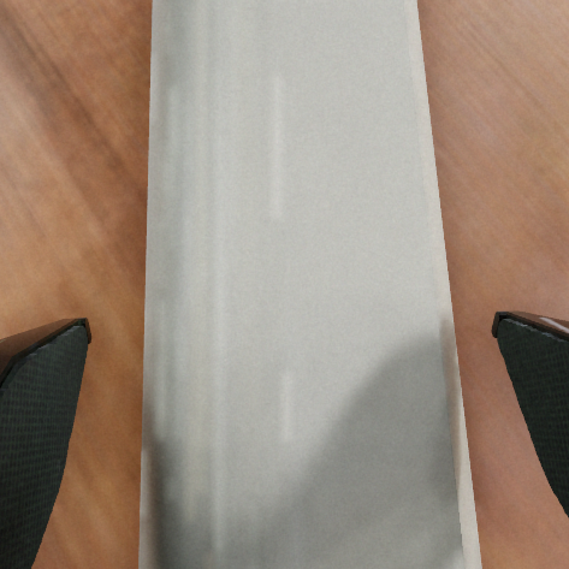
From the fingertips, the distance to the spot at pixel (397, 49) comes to 0.064 m.
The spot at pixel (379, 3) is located 0.073 m from the end effector's fingertips.
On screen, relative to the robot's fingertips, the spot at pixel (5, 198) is higher.
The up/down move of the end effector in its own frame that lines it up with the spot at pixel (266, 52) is 0.050 m up.
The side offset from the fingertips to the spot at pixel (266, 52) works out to 0.006 m to the left.
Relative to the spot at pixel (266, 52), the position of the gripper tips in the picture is lower.
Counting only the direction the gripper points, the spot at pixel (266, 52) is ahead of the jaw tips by 0.020 m.
